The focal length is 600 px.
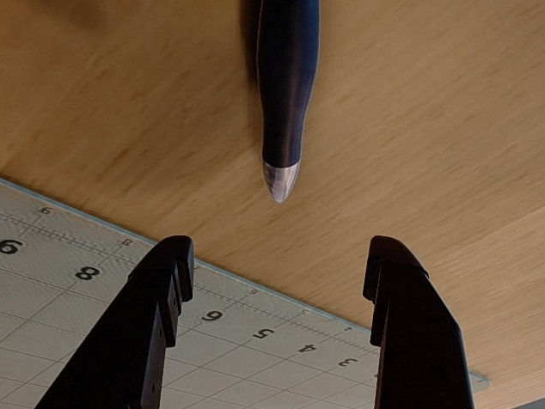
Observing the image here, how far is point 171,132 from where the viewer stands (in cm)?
14.3

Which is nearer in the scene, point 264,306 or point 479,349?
point 264,306

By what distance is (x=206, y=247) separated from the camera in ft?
0.60

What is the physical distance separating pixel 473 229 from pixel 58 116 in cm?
12.8

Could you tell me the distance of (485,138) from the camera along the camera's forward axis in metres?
0.16

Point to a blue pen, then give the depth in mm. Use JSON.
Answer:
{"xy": [293, 43], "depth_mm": 111}

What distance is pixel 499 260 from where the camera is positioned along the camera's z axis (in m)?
0.21

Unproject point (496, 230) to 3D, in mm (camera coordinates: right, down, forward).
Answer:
(71, 8, 193)

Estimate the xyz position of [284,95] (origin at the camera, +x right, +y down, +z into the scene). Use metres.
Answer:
(0.002, -0.022, 0.121)

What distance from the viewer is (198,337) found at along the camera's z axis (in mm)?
228

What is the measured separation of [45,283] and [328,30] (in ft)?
0.39

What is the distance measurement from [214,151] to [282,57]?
4.3cm

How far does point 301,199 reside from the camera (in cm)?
17.0

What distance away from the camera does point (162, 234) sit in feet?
0.58

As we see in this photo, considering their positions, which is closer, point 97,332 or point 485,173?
point 97,332

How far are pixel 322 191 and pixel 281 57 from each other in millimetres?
61

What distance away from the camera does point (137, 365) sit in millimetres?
91

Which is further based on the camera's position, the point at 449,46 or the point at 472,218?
the point at 472,218
